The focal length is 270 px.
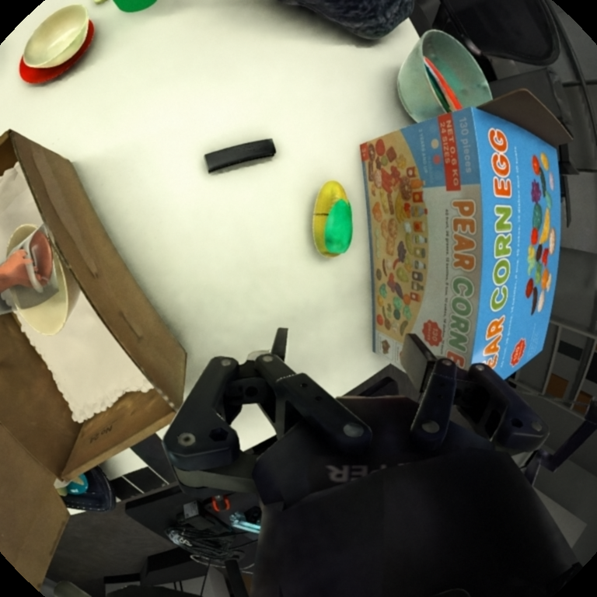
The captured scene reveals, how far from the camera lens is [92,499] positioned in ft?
0.787

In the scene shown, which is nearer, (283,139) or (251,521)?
(283,139)

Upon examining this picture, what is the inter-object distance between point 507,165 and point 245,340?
317mm

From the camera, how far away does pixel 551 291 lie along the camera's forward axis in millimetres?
242

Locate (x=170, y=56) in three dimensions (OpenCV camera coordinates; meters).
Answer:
(-0.134, -0.255, 0.179)

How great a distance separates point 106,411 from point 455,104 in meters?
0.548

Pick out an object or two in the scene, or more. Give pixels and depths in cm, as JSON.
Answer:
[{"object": "play food set box", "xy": [466, 241], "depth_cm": 19.2}, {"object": "small black bar", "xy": [249, 155], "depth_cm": 22.8}]

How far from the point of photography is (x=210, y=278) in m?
0.262

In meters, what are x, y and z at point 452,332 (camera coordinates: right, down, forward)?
(0.147, 0.032, 0.227)

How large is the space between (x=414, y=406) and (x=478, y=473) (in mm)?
60

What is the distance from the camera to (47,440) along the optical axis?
14.7 cm

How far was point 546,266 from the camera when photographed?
22.2cm

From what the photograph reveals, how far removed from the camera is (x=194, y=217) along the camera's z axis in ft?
0.791

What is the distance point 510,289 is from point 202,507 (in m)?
0.575

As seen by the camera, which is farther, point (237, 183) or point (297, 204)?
point (297, 204)

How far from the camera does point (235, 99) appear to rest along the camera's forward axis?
221 mm

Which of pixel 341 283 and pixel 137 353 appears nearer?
pixel 137 353

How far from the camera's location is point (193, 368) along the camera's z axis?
0.277 m
